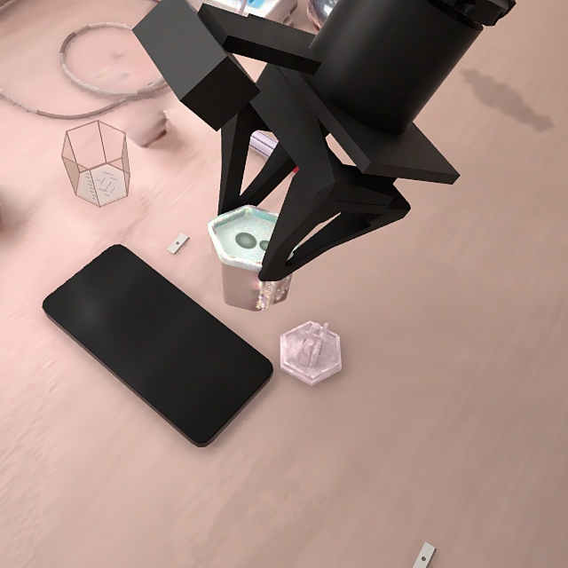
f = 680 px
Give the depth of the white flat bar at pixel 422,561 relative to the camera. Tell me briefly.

Depth: 383 mm.

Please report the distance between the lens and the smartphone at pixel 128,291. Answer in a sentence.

The depth is 456 mm.

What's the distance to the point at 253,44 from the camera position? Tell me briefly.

About 243 mm.

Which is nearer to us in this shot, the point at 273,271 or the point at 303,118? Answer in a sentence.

The point at 303,118 is closest.

